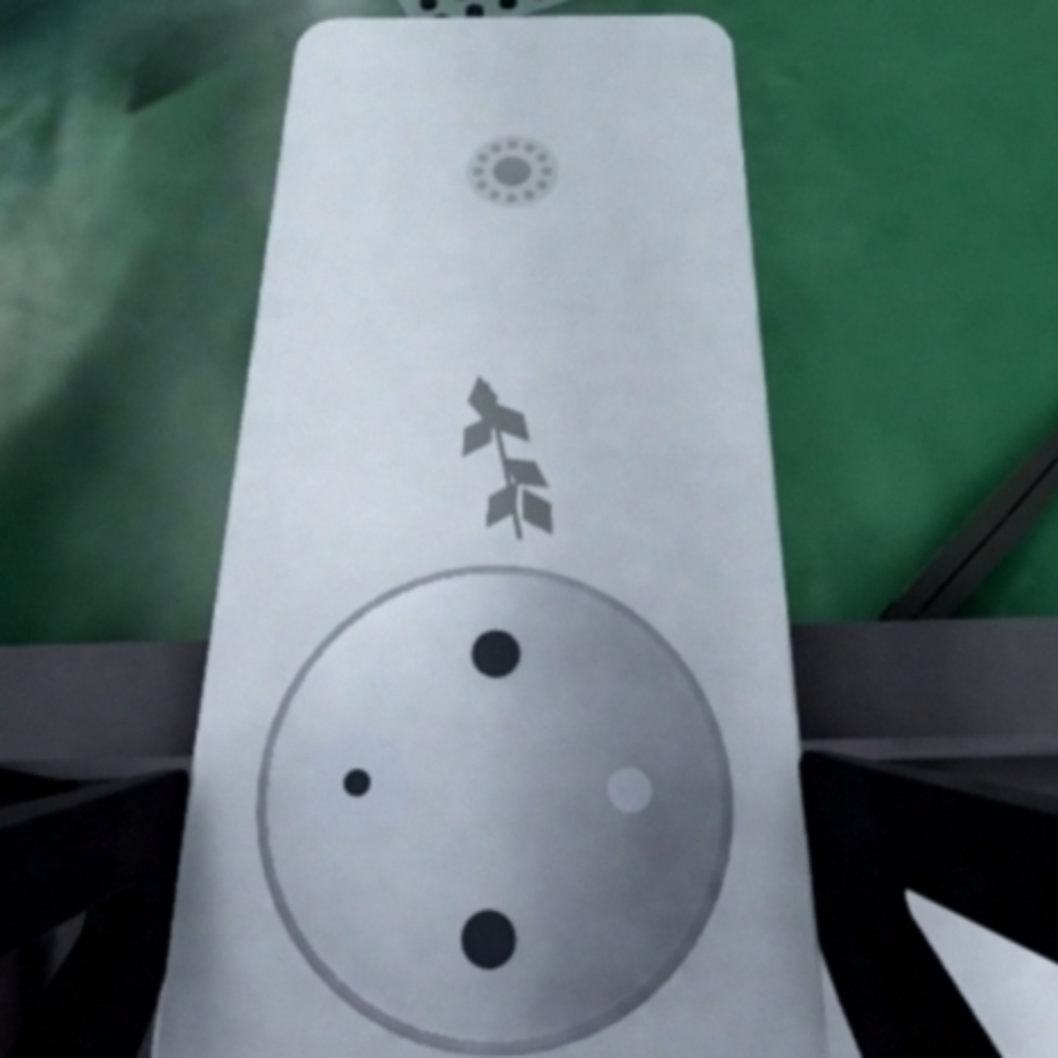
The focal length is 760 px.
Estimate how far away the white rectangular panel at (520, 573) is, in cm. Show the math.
Actual size: about 7.1 cm
Opposite edges: (221, 561), (784, 585)
Size in pixels = sqrt((784 - 221)^2 + (585 - 561)^2) = 564 px
Distance = focal length * actual size / size in pixels = 760 * 7.1 / 564 = 9.6 cm
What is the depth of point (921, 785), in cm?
6.4
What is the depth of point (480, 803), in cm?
8.6
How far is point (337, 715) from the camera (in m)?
0.09
